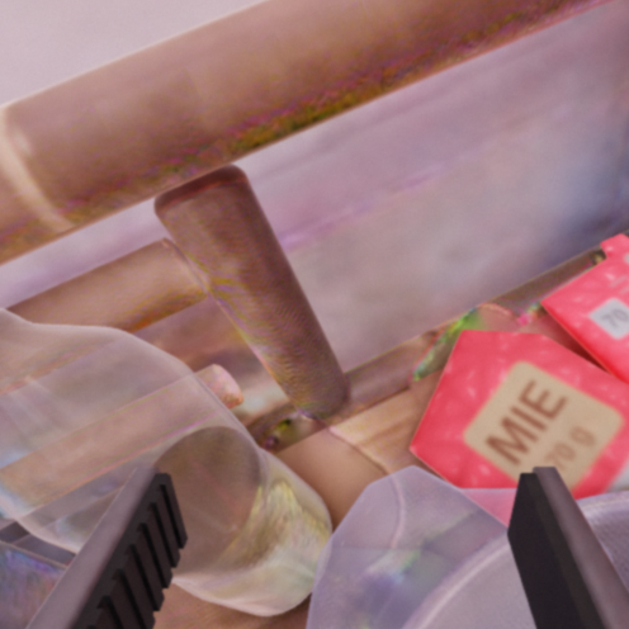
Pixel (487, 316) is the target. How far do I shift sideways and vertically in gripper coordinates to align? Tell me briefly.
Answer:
Shift 0.111 metres right and 0.100 metres down.
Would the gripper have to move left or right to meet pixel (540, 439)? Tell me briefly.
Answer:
Looks like right.
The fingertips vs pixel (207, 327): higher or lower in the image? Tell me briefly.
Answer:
In the image, the fingertips appear lower than pixel (207, 327).
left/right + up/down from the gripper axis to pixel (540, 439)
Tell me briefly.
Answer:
Go 0.107 metres right and 0.106 metres down.
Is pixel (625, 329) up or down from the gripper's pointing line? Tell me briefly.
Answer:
Shift down.
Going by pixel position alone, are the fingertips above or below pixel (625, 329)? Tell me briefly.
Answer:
The fingertips appear below pixel (625, 329) in the photo.
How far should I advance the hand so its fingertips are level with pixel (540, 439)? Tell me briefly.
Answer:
0.116 metres along the approach axis.
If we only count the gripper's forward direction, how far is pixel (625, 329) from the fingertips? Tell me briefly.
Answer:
Roughly 0.181 metres.
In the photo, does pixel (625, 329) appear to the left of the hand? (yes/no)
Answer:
no
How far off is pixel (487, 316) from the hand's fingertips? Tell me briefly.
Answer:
0.297 metres, roughly.
